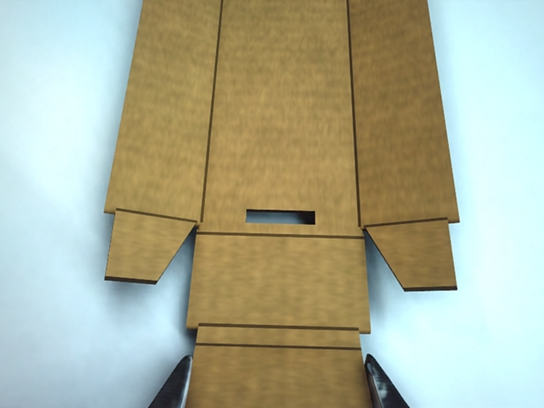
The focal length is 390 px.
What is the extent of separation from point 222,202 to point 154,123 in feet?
0.113

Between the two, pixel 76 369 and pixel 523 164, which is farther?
pixel 523 164

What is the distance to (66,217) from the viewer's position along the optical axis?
132 millimetres

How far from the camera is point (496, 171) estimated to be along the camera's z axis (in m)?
0.137

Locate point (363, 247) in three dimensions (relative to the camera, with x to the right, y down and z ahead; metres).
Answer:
(0.029, 0.013, 0.121)

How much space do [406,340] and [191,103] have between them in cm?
10.5

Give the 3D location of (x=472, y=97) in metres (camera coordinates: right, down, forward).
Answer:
(0.076, -0.040, 0.147)

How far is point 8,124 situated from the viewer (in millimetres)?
143

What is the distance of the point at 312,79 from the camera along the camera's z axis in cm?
14.3

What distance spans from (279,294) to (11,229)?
0.305 ft

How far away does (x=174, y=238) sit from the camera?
116mm

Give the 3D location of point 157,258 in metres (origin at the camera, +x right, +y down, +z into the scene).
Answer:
(-0.032, 0.015, 0.109)

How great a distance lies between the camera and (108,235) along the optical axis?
0.425 feet

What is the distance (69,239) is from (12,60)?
3.16 inches

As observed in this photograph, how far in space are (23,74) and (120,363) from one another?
11.6 centimetres

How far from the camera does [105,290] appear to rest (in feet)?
0.406

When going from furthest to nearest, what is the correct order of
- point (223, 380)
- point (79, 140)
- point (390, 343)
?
1. point (79, 140)
2. point (390, 343)
3. point (223, 380)

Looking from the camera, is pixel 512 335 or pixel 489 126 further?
pixel 489 126

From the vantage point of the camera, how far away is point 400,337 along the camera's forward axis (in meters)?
0.119

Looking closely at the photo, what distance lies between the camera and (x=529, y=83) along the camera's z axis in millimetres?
149

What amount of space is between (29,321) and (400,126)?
0.134m

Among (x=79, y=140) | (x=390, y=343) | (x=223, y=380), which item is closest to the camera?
(x=223, y=380)
